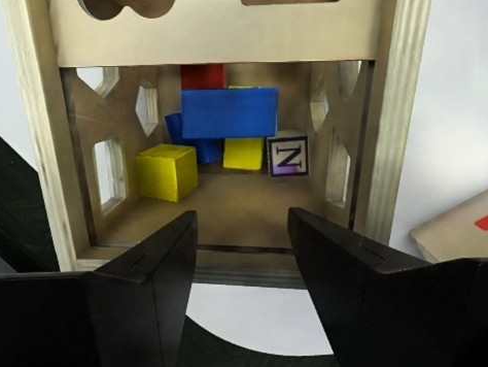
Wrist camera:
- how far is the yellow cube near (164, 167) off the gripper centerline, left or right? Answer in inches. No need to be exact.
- left: 2 inches
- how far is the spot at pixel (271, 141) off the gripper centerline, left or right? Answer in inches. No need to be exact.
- right: 1 inch
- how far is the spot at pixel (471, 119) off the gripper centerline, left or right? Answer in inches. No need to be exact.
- right: 8 inches
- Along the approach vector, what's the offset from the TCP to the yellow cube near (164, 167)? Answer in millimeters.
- 65 millimeters
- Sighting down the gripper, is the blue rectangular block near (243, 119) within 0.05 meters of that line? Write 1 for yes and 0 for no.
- 1
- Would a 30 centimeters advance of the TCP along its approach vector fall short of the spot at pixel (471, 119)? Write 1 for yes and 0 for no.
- 0
